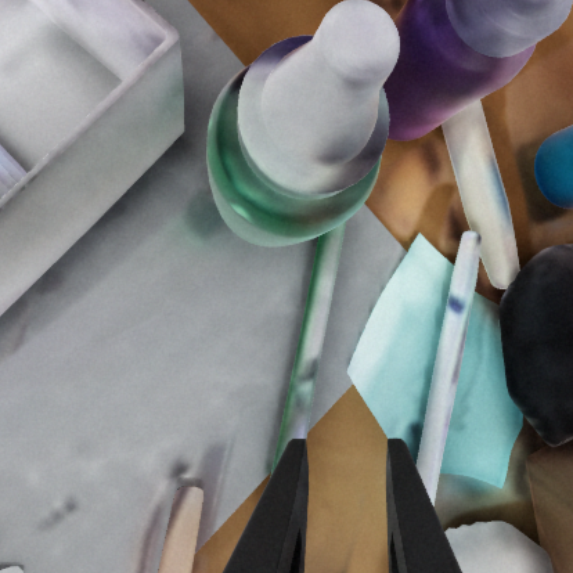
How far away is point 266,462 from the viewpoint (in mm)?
161

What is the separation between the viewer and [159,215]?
0.503 ft

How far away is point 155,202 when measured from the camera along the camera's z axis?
6.03 inches

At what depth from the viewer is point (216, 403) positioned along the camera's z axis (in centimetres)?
15.8

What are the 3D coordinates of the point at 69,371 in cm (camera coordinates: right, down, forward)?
(-5.7, 2.2, 15.4)

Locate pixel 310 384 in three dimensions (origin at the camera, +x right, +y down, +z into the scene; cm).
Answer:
(1.2, 2.8, 15.2)

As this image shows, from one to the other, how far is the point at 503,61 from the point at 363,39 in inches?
2.93

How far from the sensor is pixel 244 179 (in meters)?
0.084

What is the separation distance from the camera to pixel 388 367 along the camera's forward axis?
0.162 meters

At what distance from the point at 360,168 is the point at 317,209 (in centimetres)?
1.5

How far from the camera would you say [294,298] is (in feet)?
0.520

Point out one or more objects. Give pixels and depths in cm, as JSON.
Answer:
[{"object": "wooden stick", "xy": [184, 529], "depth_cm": 15.8}, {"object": "white pen", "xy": [438, 397], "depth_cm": 15.6}, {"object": "green pencil", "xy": [306, 381], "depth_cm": 15.1}, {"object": "blue paint bottle", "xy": [569, 166], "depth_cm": 14.4}]

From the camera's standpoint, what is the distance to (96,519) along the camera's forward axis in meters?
0.157
